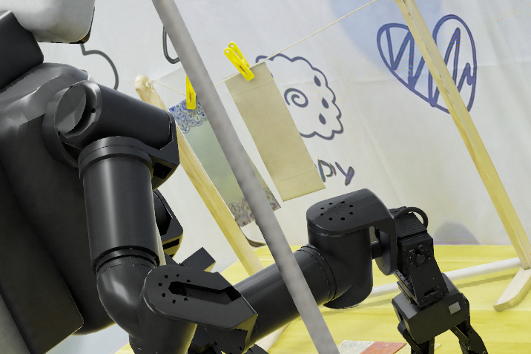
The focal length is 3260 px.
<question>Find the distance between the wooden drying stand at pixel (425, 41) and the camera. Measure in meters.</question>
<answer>About 4.46 m.</answer>
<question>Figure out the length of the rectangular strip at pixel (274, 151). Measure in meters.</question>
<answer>Roughly 0.19 m.</answer>
